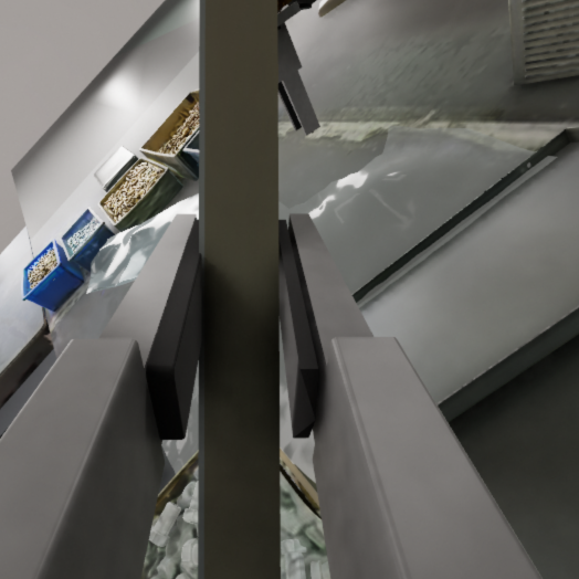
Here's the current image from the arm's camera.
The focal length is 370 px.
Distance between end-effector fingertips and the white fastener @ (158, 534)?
The Euclidean distance from the gripper fingertips to the white fastener @ (158, 534) is 246 mm.
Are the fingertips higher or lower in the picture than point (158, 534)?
In the picture, the fingertips appear higher than point (158, 534).
